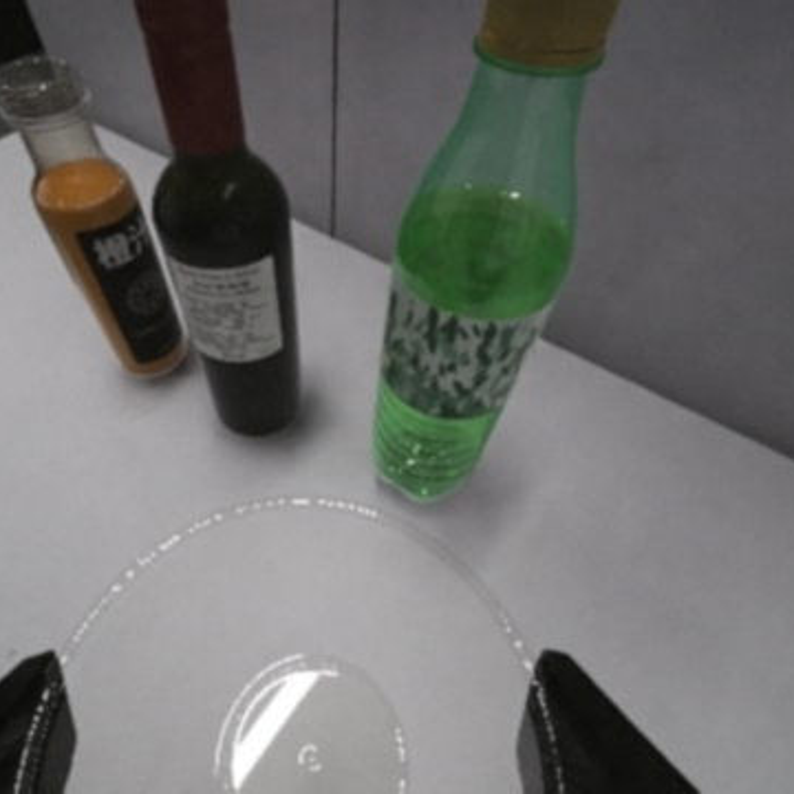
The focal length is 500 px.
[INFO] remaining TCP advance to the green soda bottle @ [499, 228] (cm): 9.3
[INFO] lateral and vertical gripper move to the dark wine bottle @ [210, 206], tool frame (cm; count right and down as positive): (-4.2, -7.8)
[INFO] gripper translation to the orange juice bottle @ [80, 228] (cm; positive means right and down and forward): (-12.0, -7.0, +20.5)
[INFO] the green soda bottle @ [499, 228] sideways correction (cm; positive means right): +5.4
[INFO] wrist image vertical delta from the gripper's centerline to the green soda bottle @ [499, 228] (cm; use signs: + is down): -7.0
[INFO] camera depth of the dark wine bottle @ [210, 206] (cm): 19.6
